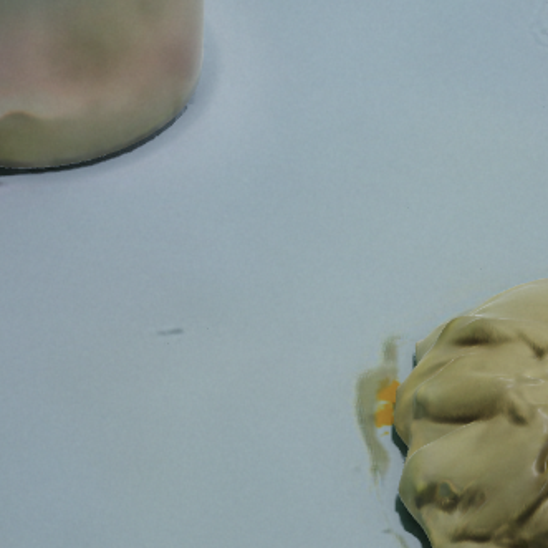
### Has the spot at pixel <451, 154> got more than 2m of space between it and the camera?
yep

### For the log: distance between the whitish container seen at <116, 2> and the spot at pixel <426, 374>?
0.34m

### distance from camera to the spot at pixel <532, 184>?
3.01m

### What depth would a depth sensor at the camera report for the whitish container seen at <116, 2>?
2.97m

